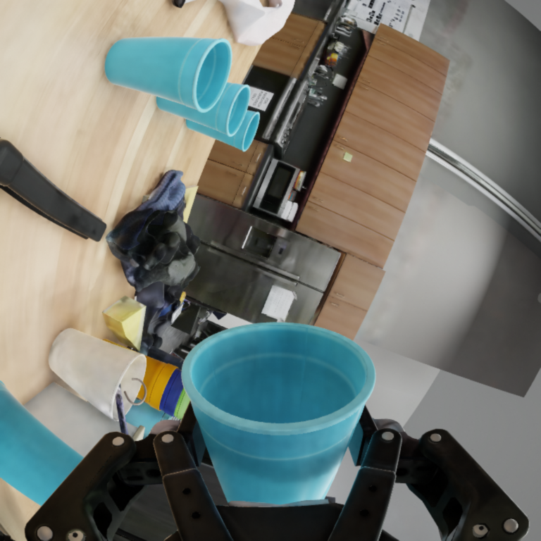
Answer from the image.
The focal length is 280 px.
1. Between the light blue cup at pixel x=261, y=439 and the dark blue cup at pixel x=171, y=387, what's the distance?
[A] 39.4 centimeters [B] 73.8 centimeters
A
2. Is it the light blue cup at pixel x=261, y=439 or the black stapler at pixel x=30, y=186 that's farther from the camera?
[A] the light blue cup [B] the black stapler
B
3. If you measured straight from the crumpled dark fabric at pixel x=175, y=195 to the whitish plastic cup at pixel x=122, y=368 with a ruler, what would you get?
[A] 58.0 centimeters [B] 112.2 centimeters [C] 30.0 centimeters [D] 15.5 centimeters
C
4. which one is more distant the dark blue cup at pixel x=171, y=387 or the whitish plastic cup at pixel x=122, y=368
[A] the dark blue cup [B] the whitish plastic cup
A
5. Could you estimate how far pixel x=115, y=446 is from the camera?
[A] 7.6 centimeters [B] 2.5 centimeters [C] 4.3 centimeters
A
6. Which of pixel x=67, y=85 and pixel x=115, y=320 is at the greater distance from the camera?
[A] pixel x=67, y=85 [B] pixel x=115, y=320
B
